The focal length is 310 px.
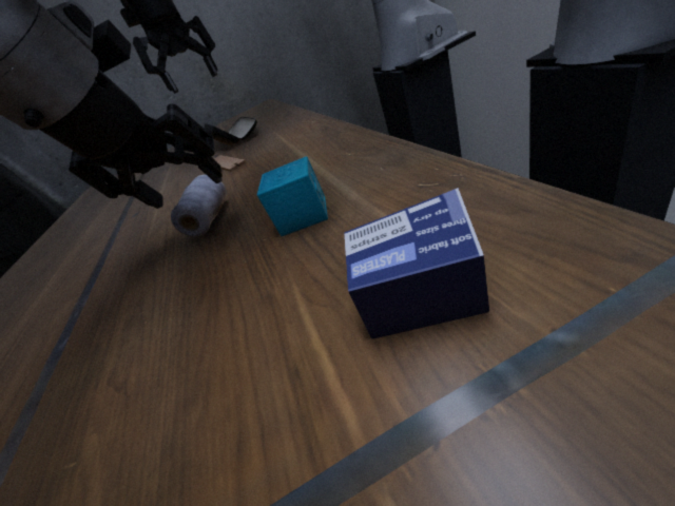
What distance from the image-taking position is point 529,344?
16.2 cm

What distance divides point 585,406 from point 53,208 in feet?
4.75

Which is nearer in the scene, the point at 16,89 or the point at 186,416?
the point at 186,416

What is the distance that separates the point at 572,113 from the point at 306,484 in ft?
1.79

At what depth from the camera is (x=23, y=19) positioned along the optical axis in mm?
217

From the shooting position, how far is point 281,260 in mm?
305

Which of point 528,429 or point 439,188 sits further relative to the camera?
point 439,188

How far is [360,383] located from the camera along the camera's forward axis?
0.18 metres

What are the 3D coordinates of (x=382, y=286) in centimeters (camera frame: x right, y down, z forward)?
(2.4, 1.8, 17.0)

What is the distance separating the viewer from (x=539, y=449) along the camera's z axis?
0.421ft

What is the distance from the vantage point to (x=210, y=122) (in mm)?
1163

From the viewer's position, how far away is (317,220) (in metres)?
0.33

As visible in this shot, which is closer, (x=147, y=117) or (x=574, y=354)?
(x=574, y=354)

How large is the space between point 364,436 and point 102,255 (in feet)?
1.74

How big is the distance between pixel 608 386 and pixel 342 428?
4.83 inches

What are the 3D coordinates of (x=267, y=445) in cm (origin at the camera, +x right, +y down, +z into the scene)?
(-3.8, 10.5, 17.0)

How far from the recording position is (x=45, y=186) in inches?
42.56
